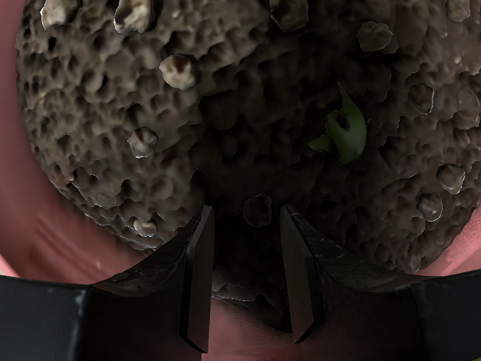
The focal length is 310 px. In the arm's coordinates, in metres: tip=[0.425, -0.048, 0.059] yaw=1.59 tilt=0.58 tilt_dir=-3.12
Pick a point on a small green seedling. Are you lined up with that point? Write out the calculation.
Small green seedling: at (353, 143)
Spot straight below the gripper: (245, 196)
Error right in the image ≈ 0.050 m
Error up in the image ≈ 0.028 m
Image right, in the arm's axes = (cos(yaw), sin(yaw)) = (cos(1.59), sin(1.59)) = (-0.019, 1.000)
Image up, in the arm's axes = (-sin(yaw), cos(yaw)) = (-1.000, -0.019)
Move = error right * image right + error up * image up = 0.050 * (-0.019, 1.000) + 0.028 * (-1.000, -0.019) = (-0.029, 0.049) m
Goal = tip + move = (0.425, -0.048) + (-0.029, 0.049) = (0.396, 0.001) m
Distance to move = sqrt((-0.029)^2 + 0.049^2) = 0.057 m
Lined up (within 0.02 m)? 0.057 >= 0.02, so no
